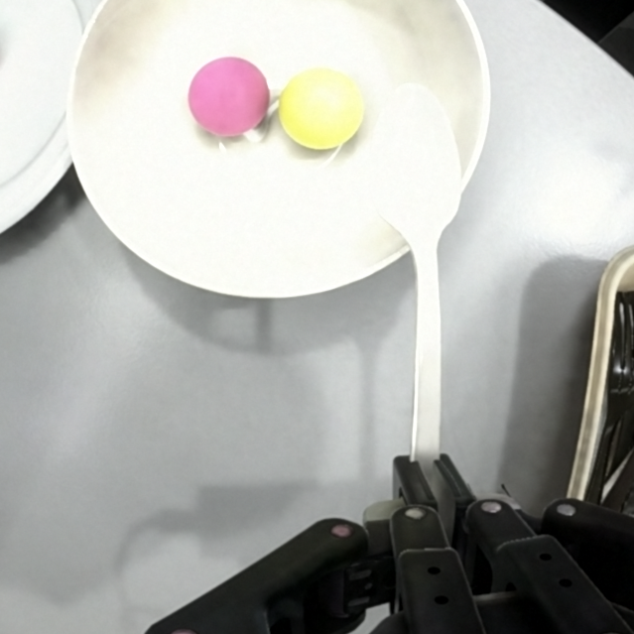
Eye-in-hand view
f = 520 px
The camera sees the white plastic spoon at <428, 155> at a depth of 7 inches.
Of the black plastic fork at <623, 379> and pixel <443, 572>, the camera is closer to pixel <443, 572>.
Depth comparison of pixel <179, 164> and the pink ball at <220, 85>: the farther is pixel <179, 164>.
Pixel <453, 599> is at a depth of 3 inches.
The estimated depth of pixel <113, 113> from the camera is 9 inches.
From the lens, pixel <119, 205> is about 8 inches away.
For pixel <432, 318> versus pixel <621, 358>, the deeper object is pixel <621, 358>.
